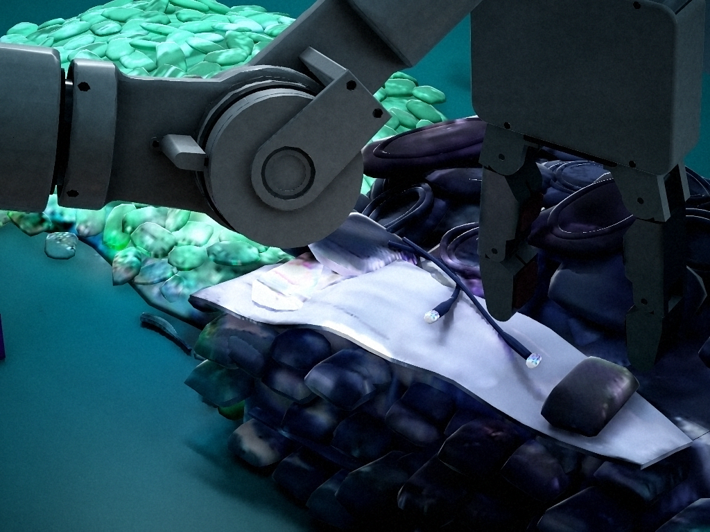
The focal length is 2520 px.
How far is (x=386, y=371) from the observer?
1.91 meters

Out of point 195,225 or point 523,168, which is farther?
point 195,225

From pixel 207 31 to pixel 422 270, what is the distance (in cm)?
63.3

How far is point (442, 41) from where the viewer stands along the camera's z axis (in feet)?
8.52

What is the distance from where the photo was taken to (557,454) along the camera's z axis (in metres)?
1.81

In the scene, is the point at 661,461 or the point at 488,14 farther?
the point at 661,461

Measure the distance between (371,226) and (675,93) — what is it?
1.417ft

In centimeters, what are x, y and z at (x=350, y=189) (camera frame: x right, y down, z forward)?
(-0.2, -4.1, 136.3)

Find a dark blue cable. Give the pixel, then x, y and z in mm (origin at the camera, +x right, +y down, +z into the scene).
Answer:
(519, 349), at (121, 61, 1842)

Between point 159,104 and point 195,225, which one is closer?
point 159,104

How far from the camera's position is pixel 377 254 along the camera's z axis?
196.5cm

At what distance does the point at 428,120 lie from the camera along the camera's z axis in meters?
2.42

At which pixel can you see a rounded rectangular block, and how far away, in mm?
(579, 393), 1798 mm

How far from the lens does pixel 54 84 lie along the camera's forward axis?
1368 millimetres

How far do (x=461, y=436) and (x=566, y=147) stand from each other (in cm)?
26.5

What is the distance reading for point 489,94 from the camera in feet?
5.57

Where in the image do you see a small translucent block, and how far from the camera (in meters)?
(65,249), 2.266 meters

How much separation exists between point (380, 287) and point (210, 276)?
0.30 meters

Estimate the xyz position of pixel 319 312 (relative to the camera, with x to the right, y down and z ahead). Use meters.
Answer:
(-0.027, 0.036, 1.932)

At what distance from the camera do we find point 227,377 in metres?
2.01
